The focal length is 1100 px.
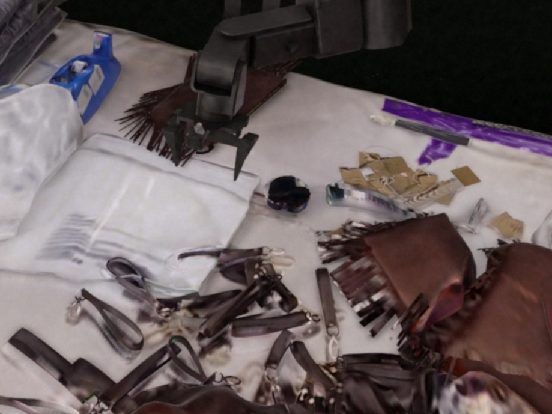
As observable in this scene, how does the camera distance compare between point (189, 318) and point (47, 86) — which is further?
point (47, 86)

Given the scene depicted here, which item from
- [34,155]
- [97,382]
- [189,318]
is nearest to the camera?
[97,382]

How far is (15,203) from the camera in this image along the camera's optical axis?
75.23 inches

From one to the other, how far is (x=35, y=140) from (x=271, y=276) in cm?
50.2

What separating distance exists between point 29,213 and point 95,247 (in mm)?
147

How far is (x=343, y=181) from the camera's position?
2094 millimetres

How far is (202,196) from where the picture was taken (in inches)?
79.37

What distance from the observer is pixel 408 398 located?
1.732 metres

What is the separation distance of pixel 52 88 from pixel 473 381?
2.996 ft

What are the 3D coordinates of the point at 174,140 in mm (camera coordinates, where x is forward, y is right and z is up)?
(1735, -160, 105)

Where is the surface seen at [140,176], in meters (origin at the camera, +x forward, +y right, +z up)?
(2.044, -0.251, 0.057)

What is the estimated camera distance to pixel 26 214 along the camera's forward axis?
195.6 centimetres

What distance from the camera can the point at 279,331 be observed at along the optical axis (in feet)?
5.936

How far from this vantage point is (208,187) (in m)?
2.034

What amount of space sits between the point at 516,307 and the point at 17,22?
1.125 metres

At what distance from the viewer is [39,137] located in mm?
1988

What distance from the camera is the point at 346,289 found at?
1888mm

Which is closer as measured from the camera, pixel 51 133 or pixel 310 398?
pixel 310 398

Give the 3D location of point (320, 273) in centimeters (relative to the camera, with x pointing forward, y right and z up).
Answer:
(190.3, 7.7, -11.4)

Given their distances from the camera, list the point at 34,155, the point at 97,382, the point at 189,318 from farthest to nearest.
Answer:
1. the point at 34,155
2. the point at 189,318
3. the point at 97,382

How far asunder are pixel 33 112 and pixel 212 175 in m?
0.349

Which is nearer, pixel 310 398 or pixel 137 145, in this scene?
pixel 310 398

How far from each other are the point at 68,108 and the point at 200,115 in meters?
0.424
